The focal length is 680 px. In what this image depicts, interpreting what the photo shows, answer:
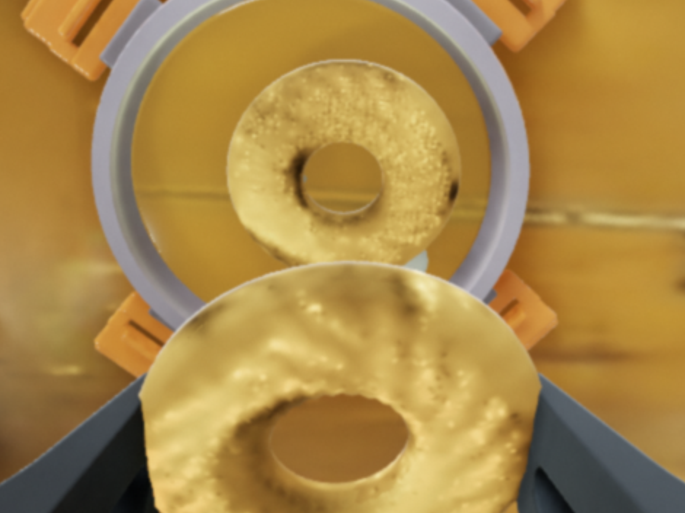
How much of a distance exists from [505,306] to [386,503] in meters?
0.111

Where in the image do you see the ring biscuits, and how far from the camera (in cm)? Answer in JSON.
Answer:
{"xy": [467, 474], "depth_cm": 10.4}

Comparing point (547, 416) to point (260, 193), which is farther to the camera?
point (260, 193)

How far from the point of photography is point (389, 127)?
173mm

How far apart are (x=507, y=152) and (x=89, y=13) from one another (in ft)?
0.376

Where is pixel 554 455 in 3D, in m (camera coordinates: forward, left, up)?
(0.092, -0.028, -0.027)

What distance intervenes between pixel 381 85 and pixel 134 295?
3.83 inches

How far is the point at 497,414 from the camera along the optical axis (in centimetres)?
9.9

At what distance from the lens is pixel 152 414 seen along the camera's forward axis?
9.6 cm

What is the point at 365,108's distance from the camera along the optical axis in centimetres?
17.1

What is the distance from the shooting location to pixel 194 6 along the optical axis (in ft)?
0.540

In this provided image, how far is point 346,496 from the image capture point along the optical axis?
0.109 metres

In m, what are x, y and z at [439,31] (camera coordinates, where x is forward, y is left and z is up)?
(0.175, -0.025, 0.058)

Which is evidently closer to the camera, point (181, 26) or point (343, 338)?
point (343, 338)

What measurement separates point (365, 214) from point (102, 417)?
109 millimetres

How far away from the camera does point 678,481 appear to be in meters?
0.075

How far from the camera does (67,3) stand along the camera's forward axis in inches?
6.75

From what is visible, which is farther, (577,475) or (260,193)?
(260,193)
